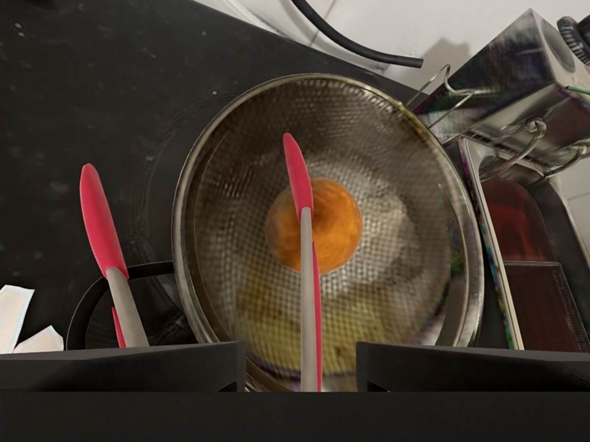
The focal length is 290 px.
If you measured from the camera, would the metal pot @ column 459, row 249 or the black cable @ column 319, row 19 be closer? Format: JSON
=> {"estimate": "metal pot"}
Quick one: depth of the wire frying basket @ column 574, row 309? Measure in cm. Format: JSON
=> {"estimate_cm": 30.3}
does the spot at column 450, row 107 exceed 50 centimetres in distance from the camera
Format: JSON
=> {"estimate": false}
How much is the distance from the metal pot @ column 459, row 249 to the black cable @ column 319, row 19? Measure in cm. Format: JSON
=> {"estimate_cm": 30.6}
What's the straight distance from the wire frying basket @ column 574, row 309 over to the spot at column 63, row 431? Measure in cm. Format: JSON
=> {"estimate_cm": 42.8}
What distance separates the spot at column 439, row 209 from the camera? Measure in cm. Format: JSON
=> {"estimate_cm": 28.1}
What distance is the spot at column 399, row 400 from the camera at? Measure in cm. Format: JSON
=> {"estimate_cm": 2.1}
